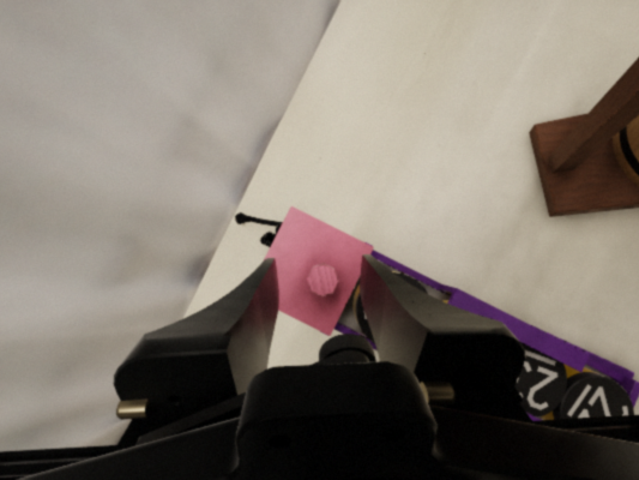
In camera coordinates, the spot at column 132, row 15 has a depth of 20.6 centimetres.
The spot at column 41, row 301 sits 22.6 centimetres from the camera.
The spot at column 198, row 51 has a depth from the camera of 25.2 centimetres.
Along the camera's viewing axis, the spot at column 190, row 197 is 30.9 centimetres out.
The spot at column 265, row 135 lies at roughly 36.8 centimetres from the camera.
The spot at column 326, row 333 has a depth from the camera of 15.8 centimetres.
